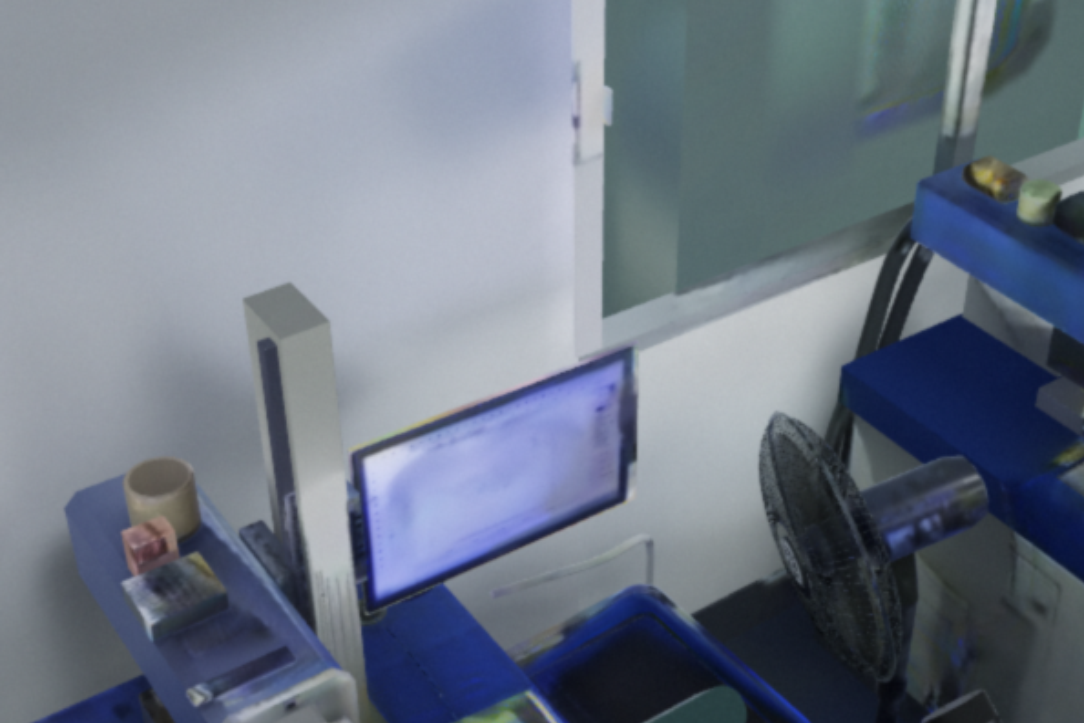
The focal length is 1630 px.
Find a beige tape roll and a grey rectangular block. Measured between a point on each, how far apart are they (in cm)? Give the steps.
Beige tape roll: pixel (157, 490), depth ≈ 206.8 cm
Grey rectangular block: pixel (163, 610), depth ≈ 189.0 cm
Gap across the image ≈ 13.7 cm
Depth gap = 206.8 − 189.0 = 17.8 cm
Distance = √(gap across the image² + depth gap²) = √(13.7² + 17.8²) = 22.5 cm
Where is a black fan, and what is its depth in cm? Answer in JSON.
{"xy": [829, 528], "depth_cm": 232.4}
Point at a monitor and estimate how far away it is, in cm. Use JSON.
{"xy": [488, 508], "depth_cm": 220.6}
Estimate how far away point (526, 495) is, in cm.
224.0
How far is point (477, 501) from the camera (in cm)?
218.7
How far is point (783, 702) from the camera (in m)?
2.504
